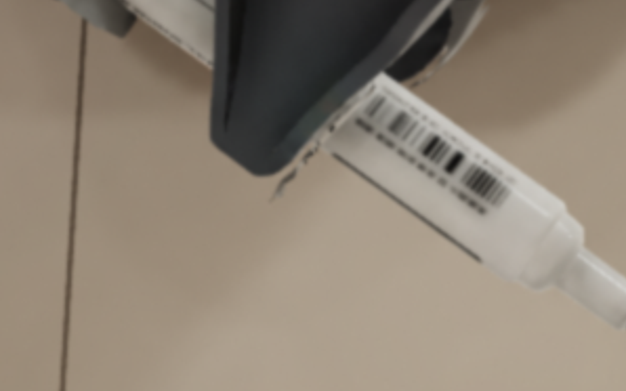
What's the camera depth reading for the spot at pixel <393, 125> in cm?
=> That's 42.3cm.
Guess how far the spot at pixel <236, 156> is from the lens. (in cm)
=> That's 41.8cm.
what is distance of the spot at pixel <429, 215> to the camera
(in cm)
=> It's roughly 42.5cm from the lens.
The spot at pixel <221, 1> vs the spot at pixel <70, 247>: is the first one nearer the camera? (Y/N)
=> Y
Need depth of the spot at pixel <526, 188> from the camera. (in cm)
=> Roughly 42.3cm from the viewpoint.
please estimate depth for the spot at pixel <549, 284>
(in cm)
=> The camera is 42.4cm from the spot at pixel <549, 284>.
